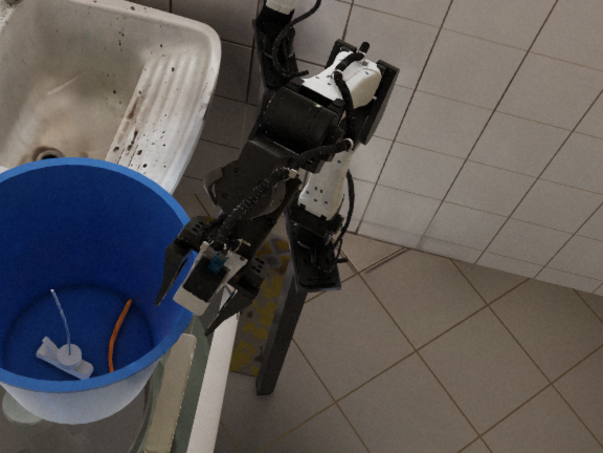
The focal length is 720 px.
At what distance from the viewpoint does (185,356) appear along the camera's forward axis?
3.495ft

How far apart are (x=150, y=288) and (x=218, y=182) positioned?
389 mm

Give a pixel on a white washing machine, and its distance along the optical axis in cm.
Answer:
(223,345), 114.0 cm

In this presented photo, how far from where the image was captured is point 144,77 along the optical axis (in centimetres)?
160.8

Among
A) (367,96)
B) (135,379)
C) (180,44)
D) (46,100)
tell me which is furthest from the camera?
(46,100)

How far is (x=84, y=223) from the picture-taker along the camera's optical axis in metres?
0.974

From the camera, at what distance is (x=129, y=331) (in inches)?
42.09

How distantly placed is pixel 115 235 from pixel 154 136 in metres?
0.526

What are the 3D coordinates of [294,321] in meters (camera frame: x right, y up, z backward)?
(-0.015, -0.211, -1.606)

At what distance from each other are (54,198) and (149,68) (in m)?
0.767

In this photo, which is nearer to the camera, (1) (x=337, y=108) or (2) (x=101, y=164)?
(1) (x=337, y=108)

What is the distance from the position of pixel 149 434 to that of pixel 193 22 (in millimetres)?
956

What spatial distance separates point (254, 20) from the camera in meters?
1.603

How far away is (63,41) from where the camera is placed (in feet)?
5.470

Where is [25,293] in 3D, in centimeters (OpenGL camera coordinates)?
(-38.9, -9.4, -103.1)

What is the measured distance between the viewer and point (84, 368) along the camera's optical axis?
1.003 m

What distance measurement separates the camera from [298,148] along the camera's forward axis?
0.750 metres

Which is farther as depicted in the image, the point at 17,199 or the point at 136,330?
the point at 136,330
